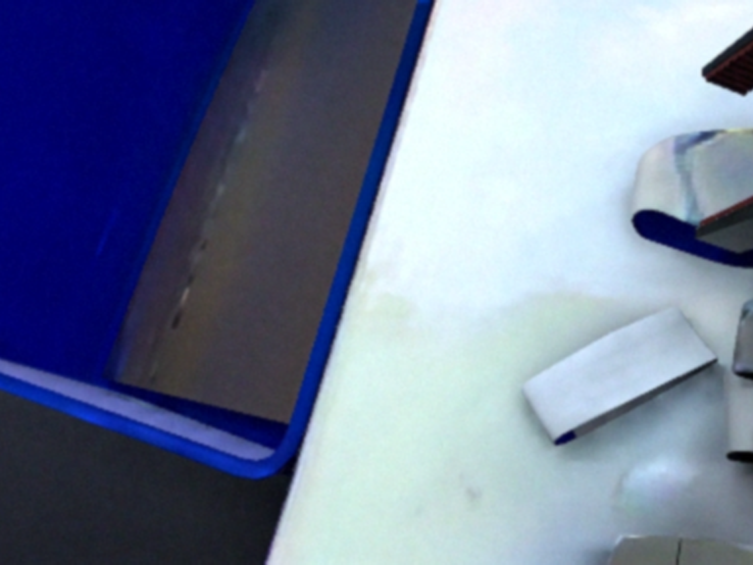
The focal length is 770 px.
the white strip seen at (661, 363) width, estimated	36 mm.
the white strip seen at (661, 363) longest visible dimension	84 mm.
distance camera to the white strip seen at (661, 363)	354 mm.
